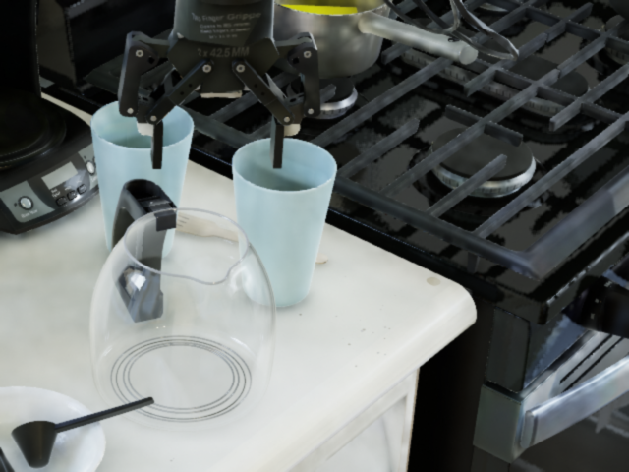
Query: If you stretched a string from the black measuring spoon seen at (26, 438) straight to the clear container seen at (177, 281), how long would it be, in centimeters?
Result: 16
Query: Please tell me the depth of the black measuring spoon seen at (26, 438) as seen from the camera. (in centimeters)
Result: 144
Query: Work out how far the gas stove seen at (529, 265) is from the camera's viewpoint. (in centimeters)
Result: 168
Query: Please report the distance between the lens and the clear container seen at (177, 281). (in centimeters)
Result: 144
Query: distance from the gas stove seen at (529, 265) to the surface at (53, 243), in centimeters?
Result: 43
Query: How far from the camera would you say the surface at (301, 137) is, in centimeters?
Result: 196
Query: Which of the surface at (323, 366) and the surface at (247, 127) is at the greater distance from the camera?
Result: surface at (247, 127)
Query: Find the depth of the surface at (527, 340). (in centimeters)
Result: 172
